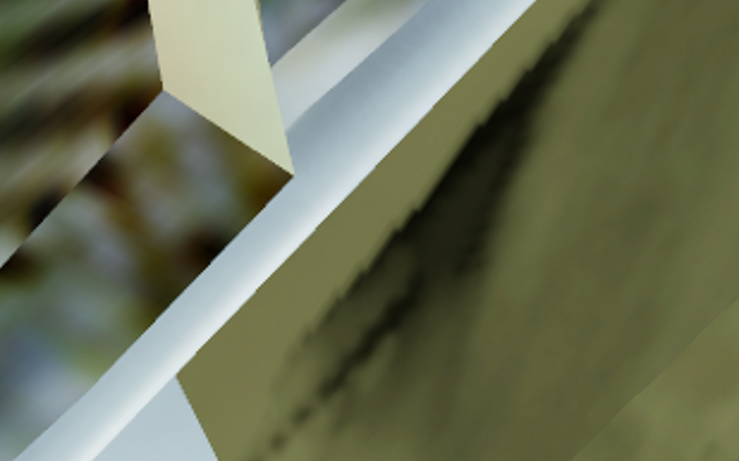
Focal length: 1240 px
[INFO] the spot at pixel (x=510, y=335) depth value: 28.1 cm
[INFO] farther of the spot at pixel (x=104, y=115) and the spot at pixel (x=340, y=392): the spot at pixel (x=340, y=392)
[INFO] the spot at pixel (x=192, y=199) camera range: 5.5 cm
[INFO] the spot at pixel (x=510, y=335) → the spot at pixel (x=534, y=161) length: 4.5 cm
[INFO] estimated depth of the spot at pixel (x=534, y=161): 29.8 cm
[INFO] Euclidean the spot at pixel (x=340, y=392)–the spot at pixel (x=104, y=115): 26.3 cm
[INFO] measured distance the spot at pixel (x=192, y=199) to the spot at pixel (x=551, y=101): 25.4 cm
[INFO] the spot at pixel (x=551, y=101) depth from viewpoint: 30.2 cm
